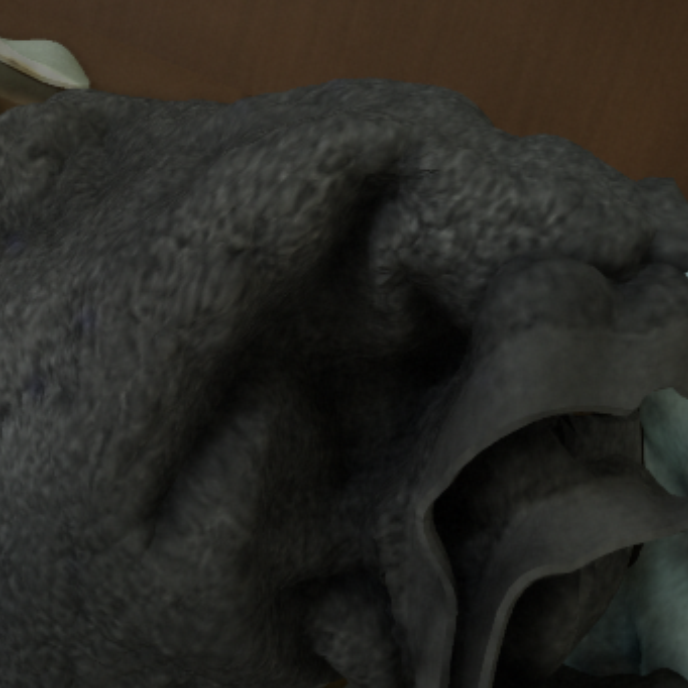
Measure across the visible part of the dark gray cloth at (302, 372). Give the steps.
Real span ≈ 13.3 cm
Edges: (278, 93), (329, 681)
Span in pixels = √((329 − 278)² + (681 − 93)²) = 590 px
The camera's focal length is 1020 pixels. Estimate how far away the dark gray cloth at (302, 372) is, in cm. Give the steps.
Distance = focal length × real span / span in pixels = 1020 × 13.3 / 590 = 23.0 cm
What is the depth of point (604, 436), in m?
0.22
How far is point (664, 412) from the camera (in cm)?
27.0
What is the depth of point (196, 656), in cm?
20.1
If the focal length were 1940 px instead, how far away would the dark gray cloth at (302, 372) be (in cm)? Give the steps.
Distance = focal length × real span / span in pixels = 1940 × 13.3 / 590 = 43.7 cm
